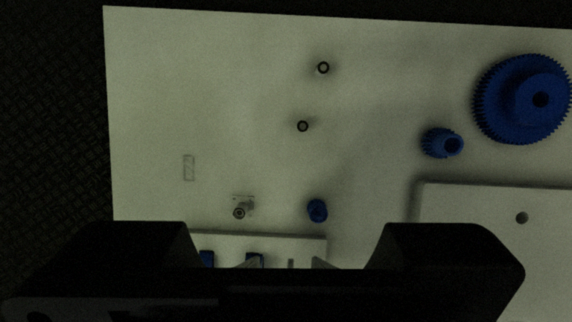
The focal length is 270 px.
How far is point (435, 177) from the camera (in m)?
0.203
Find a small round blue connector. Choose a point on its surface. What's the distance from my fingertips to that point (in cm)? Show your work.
Where the fingertips would meet: at (285, 262), depth ≈ 15.6 cm
Small round blue connector: at (318, 211), depth ≈ 19.3 cm
Ahead = object depth - fingertip depth = 19.3 - 15.6 = 3.7 cm
Right of the fingertips ≈ 2.4 cm
Down from the fingertips ≈ -2.3 cm
Total distance = √(ahead² + right² + down²) = √(3.7² + 2.4² + (-2.3)²) = 5.0 cm
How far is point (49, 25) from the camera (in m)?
0.195
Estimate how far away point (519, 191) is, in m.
0.191
